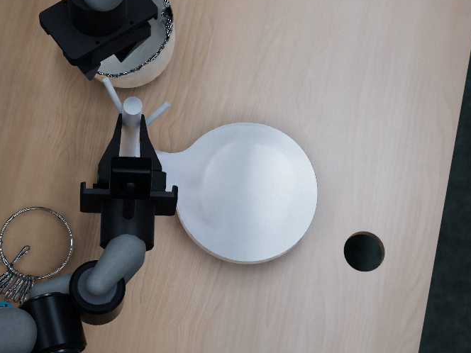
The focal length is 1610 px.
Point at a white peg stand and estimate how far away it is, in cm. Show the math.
Location: (262, 205)
Opposite edges: (178, 217), (313, 169)
Size in pixels = √((313 − 178)² + (217 − 169)²) = 143 px
Physical size ≈ 17.3 cm
Distance = focal length × physical size / size in pixels = 1610 × 17.3 / 143 = 194.8 cm
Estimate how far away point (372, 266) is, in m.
2.55
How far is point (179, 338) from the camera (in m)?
1.91
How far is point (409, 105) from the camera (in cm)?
199.9
